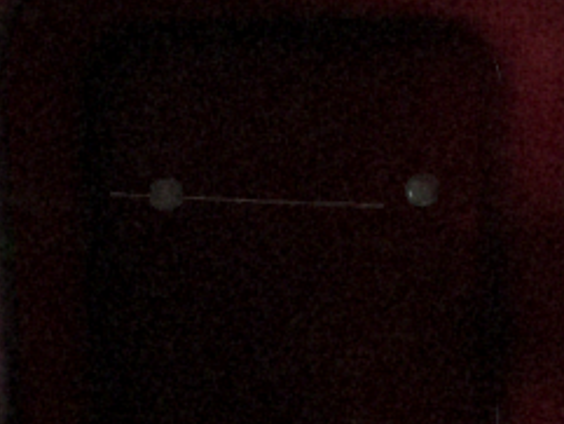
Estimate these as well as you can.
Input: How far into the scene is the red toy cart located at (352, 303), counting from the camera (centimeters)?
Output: Approx. 8.6 cm.
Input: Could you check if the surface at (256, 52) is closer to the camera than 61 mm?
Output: No.
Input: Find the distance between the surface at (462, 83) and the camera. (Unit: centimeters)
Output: Approx. 8.5 cm.
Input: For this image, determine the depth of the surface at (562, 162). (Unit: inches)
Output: Approx. 2.9 in.
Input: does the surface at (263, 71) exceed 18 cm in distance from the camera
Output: No.
